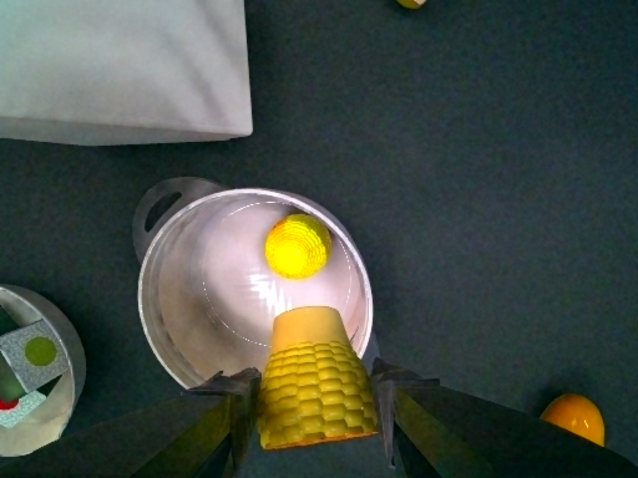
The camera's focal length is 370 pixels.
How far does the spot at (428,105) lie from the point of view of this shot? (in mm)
208 mm.

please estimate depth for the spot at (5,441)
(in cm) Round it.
25 cm.

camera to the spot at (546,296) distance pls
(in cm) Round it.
22 cm.

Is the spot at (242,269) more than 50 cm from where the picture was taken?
No.

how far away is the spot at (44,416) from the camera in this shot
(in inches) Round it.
10 in.

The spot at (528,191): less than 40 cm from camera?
Yes.

